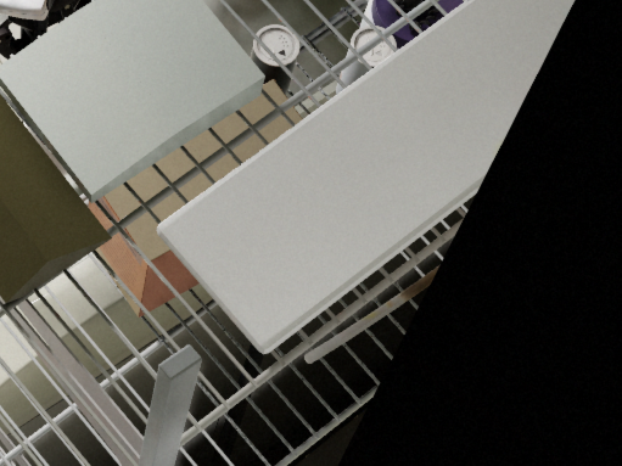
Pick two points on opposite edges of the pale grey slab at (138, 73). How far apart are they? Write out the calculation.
Real span ~ 15.7 cm
Opposite edges: (43, 142), (216, 18)
Span in pixels = sqrt((216 - 43)**2 + (142 - 18)**2) = 213 px
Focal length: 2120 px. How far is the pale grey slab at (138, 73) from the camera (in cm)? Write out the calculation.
Depth = focal length * real span / span in pixels = 2120 * 15.7 / 213 = 156.3 cm
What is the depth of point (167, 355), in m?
2.308
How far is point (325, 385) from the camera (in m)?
2.989
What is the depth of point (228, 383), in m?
2.610
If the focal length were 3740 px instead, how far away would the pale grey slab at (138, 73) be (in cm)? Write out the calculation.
Depth = focal length * real span / span in pixels = 3740 * 15.7 / 213 = 275.7 cm
